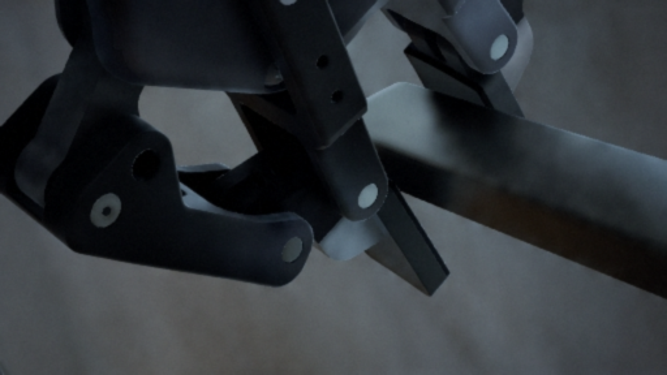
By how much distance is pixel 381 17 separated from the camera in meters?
0.44

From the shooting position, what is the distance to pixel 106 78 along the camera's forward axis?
0.26 meters

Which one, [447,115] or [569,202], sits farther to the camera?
[447,115]

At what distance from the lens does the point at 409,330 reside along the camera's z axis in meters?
0.54

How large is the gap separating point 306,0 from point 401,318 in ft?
0.94

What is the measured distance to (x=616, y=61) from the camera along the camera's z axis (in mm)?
352

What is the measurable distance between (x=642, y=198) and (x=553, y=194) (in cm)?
1.8

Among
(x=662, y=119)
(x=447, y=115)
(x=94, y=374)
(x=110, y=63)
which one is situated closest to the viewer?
(x=110, y=63)

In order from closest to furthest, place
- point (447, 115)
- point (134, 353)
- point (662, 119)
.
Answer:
point (447, 115), point (662, 119), point (134, 353)

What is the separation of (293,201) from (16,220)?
70.8 cm

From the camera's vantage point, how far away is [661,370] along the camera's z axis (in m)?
0.41

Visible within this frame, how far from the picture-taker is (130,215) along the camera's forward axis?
0.849 feet

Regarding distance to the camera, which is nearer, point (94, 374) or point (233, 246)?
point (233, 246)

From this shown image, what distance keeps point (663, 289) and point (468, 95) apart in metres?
0.08

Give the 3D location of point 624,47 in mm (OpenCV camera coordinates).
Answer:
(64, -31, 347)

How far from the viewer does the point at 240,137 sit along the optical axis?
0.58 metres

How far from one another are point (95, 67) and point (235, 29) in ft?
0.08

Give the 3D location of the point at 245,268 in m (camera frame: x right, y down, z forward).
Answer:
(-0.016, 0.015, 0.284)

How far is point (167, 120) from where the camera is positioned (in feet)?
2.08

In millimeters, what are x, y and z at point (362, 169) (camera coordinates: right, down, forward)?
(6, -3, 295)

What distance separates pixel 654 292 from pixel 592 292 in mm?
161

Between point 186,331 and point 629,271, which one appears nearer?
point 629,271

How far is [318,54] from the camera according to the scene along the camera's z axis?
26.7 cm
